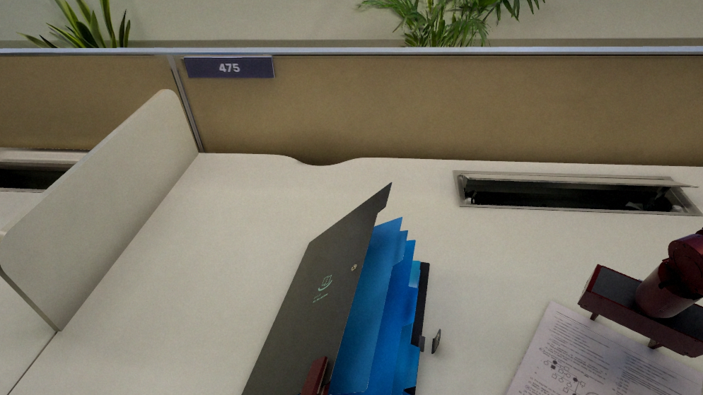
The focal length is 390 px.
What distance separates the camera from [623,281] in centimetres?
51.1

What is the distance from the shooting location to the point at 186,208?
0.904 metres

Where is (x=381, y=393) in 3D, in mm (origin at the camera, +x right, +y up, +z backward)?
(38, -244, -488)

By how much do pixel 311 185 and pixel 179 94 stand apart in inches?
16.76

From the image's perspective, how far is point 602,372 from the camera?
56.0cm

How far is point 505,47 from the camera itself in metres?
0.868

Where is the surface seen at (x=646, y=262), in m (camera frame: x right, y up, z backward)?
(0.546, -0.121, -0.719)

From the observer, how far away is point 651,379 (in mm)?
550

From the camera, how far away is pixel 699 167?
0.932m

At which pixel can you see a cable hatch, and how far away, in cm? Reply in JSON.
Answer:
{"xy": [681, 203], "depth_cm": 83.7}

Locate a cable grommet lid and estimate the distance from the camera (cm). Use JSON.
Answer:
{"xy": [633, 182], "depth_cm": 83.7}

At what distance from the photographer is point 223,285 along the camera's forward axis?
0.727 meters

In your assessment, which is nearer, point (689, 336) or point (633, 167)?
point (689, 336)

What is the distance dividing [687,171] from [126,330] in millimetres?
1239

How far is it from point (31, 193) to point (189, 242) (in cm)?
49.8

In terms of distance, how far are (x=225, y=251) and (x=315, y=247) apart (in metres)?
0.197

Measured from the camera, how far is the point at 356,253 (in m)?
0.565

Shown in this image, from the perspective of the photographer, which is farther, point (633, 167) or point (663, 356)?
point (633, 167)

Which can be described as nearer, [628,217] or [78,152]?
[628,217]
